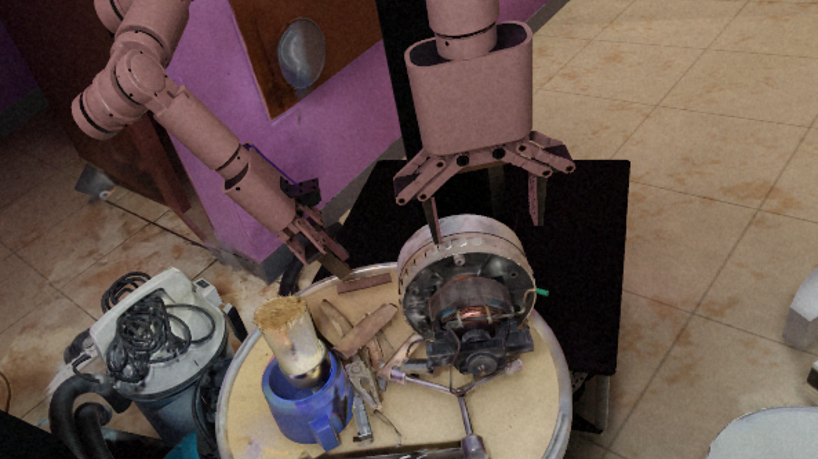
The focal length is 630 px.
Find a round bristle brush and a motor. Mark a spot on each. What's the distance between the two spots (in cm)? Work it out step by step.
Round bristle brush: pixel (288, 324), depth: about 61.8 cm
Motor: pixel (450, 295), depth: about 63.5 cm
Gap across the image: about 16.5 cm
Depth gap = 63.5 - 61.8 = 1.7 cm
Straight-line distance = sqrt(gap across the image^2 + depth gap^2) = sqrt(16.5^2 + 1.7^2) = 16.6 cm
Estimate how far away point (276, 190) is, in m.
0.716
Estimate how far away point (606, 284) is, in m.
1.073
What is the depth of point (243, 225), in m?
1.676
